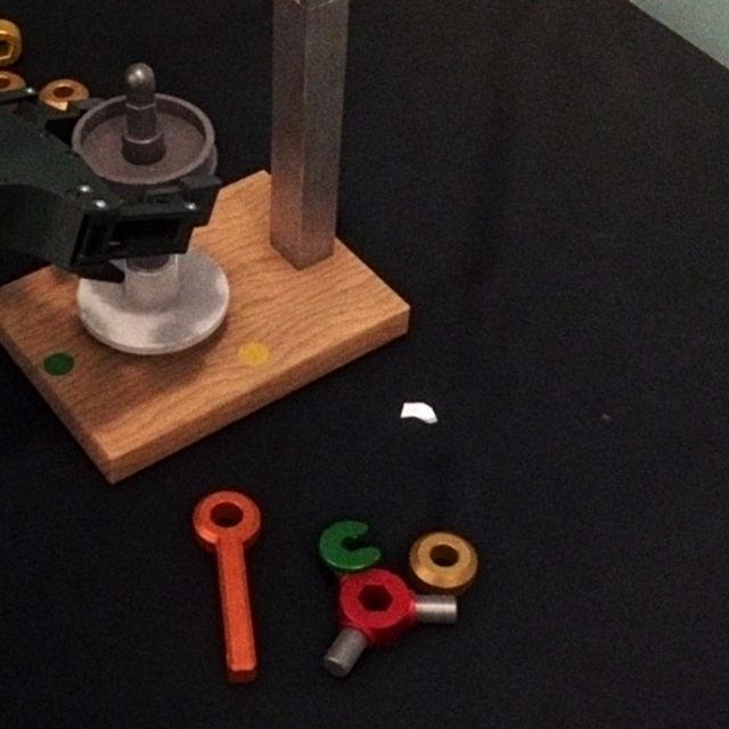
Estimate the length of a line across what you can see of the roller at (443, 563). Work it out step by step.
True span ≈ 2.5 cm
Edges: (409, 562), (477, 565)
Span in pixels = √((477 - 409)² + (565 - 562)²) = 68 px
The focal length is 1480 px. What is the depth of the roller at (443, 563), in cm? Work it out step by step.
Depth = focal length · true span / span in pixels = 1480 · 2.5 / 68 = 54.4 cm
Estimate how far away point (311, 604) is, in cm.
55.9
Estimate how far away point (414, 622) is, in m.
0.543
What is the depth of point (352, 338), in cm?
62.9
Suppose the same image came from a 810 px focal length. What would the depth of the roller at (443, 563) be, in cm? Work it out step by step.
Depth = focal length · true span / span in pixels = 810 · 2.5 / 68 = 29.8 cm
